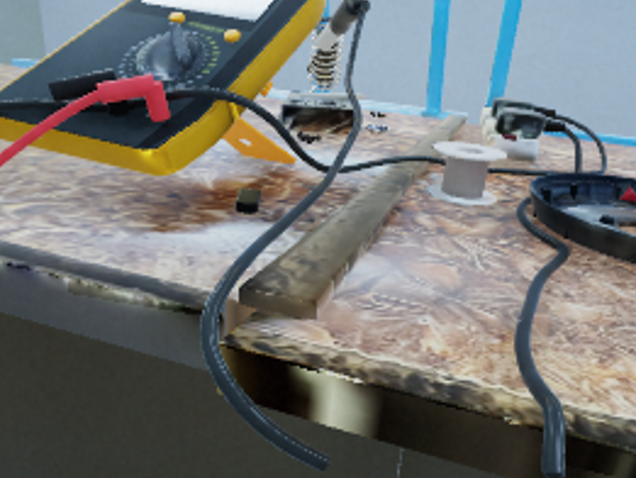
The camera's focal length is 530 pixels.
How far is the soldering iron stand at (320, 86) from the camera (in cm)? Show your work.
Actual size ≈ 12.1 cm
Edge pixels: (315, 131), (329, 17)
Apparent size = √((329 - 315)² + (131 - 17)²) = 115 px
Depth = focal length × actual size / apparent size = 530 × 12.1 / 115 = 55.8 cm
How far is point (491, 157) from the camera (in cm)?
38.7
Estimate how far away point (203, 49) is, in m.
0.329
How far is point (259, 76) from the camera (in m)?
0.331
